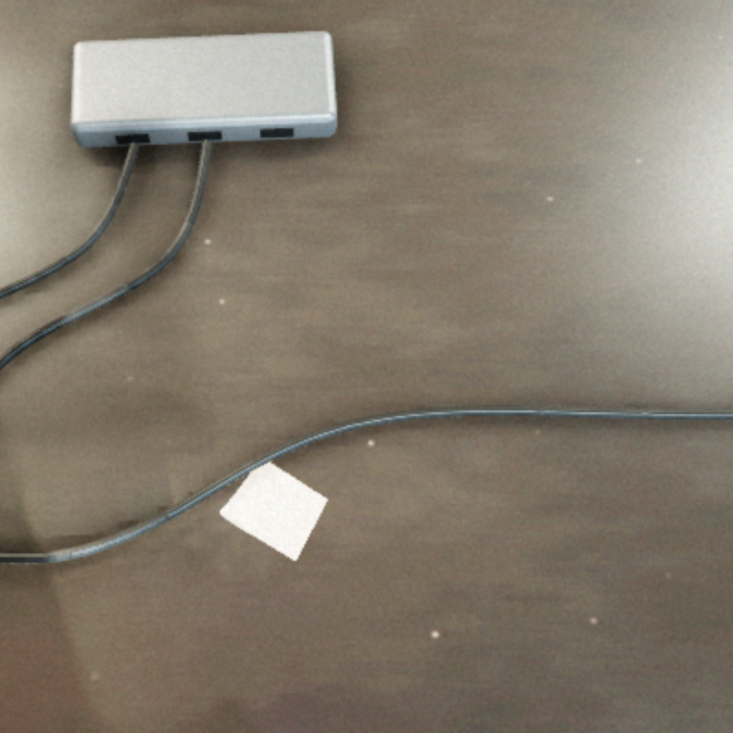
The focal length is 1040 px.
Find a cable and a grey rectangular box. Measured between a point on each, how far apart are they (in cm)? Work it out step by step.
Cable: at (633, 413), depth ≈ 39.1 cm
Grey rectangular box: at (235, 87), depth ≈ 43.1 cm
Offset across the image ≈ 20.1 cm
Depth offset = 43.1 - 39.1 = 4.0 cm
Total distance = sqrt(offset across the image^2 + depth offset^2) = sqrt(20.1^2 + 4.0^2) = 20.5 cm
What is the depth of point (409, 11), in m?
0.463
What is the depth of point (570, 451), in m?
0.391
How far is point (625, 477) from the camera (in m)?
0.387
